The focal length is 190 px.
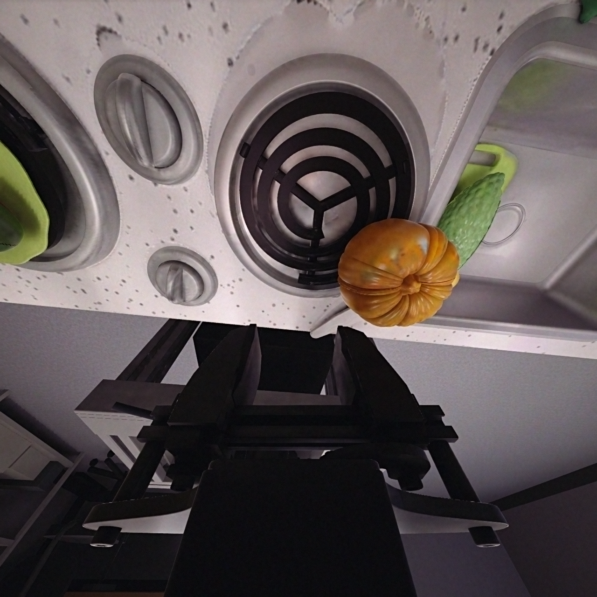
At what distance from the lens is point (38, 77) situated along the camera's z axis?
0.320 feet

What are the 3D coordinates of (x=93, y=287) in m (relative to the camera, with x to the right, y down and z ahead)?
(-0.179, -0.010, 0.168)

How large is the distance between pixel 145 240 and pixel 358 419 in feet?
0.589

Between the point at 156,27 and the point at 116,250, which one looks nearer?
the point at 156,27

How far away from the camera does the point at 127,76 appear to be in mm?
88

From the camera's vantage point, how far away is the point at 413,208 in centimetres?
12.0

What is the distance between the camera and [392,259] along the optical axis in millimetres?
89

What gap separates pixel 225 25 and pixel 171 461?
0.612m

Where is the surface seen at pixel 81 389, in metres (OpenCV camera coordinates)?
(-1.364, 0.574, 1.208)

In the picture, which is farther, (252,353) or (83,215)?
(83,215)

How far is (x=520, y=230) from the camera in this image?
202 mm

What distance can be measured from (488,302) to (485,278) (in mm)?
44

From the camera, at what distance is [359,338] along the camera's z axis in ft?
0.285

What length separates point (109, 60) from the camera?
3.64 inches

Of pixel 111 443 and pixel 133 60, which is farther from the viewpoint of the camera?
pixel 111 443

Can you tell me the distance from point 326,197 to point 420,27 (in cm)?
8.0

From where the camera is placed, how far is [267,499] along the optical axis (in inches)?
1.06
